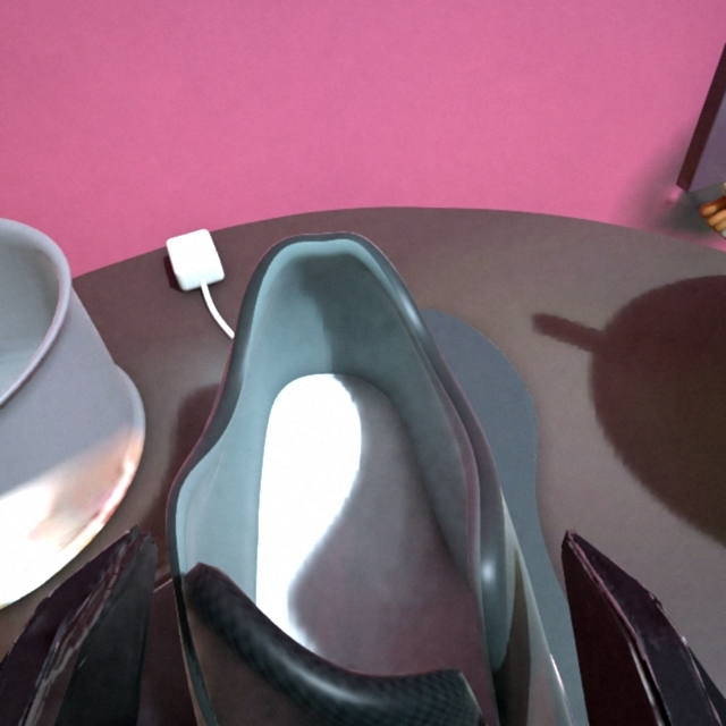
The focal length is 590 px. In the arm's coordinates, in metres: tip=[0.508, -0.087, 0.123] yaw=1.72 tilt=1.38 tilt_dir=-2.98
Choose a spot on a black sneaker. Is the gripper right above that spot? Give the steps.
Black sneaker: pixel (359, 415)
Going straight down, the gripper lands at: (382, 673)
Offset right in the image ≈ -0.007 m
Offset up in the image ≈ 0.095 m
Image right, in the arm's axes = (cos(yaw), sin(yaw)) = (cos(1.72), sin(1.72)) = (-0.149, 0.989)
Image up, in the arm's axes = (-sin(yaw), cos(yaw)) = (-0.989, -0.149)
Move = offset right × image right + offset up × image up = -0.007 × (-0.149, 0.989) + 0.095 × (-0.989, -0.149) = (-0.093, -0.021) m
Goal = tip + move = (0.508, -0.087) + (-0.093, -0.021) = (0.415, -0.108) m
Distance to move = √((-0.093)² + (-0.021)²) = 0.095 m
Lined up (within 0.02 m)? 0.095 ≥ 0.02, so no
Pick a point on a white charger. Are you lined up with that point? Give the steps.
White charger: pixel (201, 259)
Going straight down, the gripper lands at: (382, 673)
Offset right in the image ≈ -0.113 m
Offset up in the image ≈ 0.253 m
Image right, in the arm's axes = (cos(yaw), sin(yaw)) = (cos(1.72), sin(1.72)) = (-0.149, 0.989)
Image up, in the arm's axes = (-sin(yaw), cos(yaw)) = (-0.989, -0.149)
Move = offset right × image right + offset up × image up = -0.113 × (-0.149, 0.989) + 0.253 × (-0.989, -0.149) = (-0.233, -0.149) m
Goal = tip + move = (0.508, -0.087) + (-0.233, -0.149) = (0.275, -0.236) m
Distance to move = √((-0.233)² + (-0.149)²) = 0.277 m
Lined up (within 0.02 m)? 0.277 ≥ 0.02, so no
